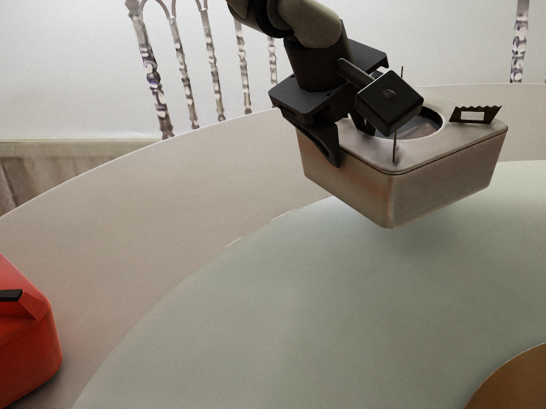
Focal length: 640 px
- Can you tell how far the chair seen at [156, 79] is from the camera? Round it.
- Roughly 49 inches.
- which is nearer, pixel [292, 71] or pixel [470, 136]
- Pixel [470, 136].
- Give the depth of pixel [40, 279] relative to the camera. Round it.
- Maybe 27 inches.
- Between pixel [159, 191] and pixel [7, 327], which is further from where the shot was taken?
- The more distant is pixel [159, 191].
